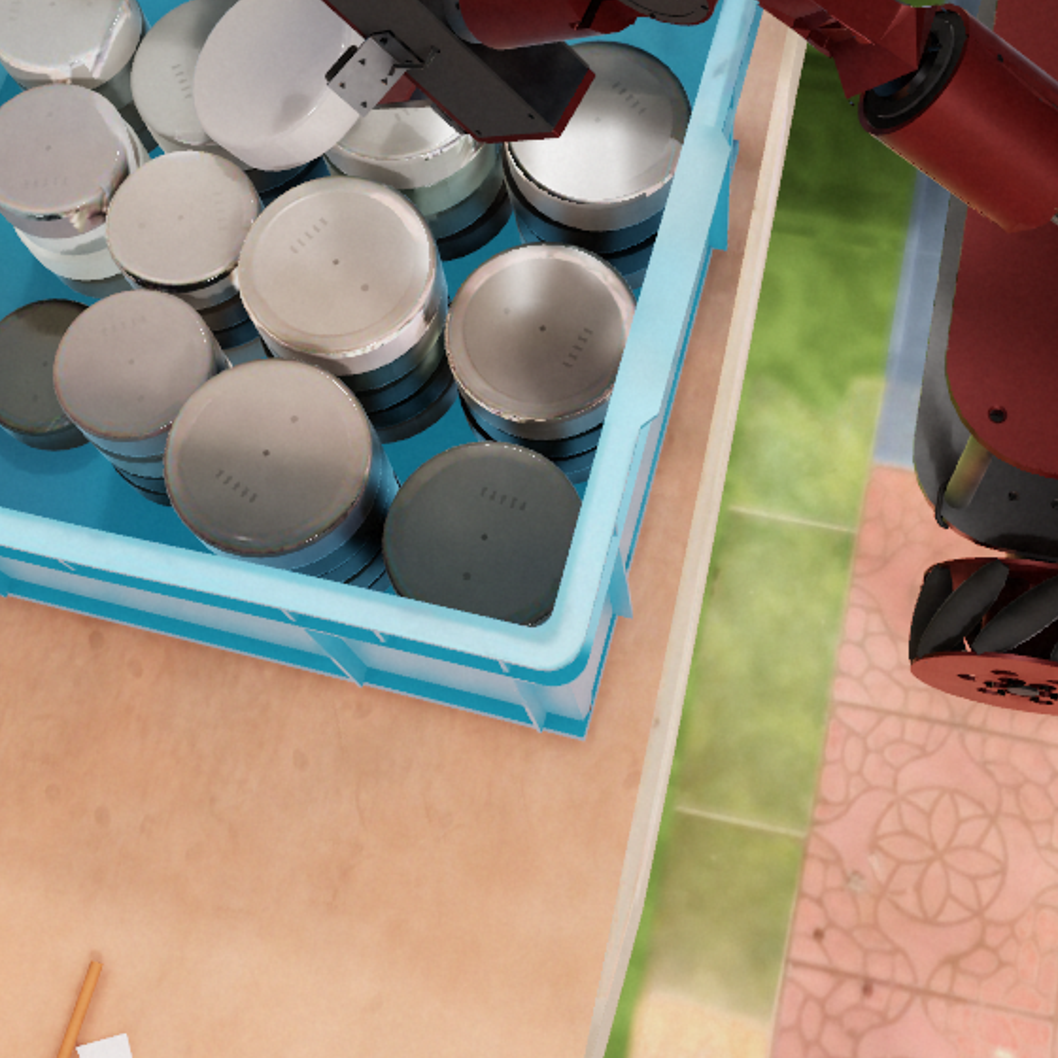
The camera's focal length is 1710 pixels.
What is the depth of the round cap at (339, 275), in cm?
97.5
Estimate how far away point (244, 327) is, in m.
1.081
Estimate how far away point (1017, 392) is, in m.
1.119
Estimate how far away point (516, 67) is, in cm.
86.3
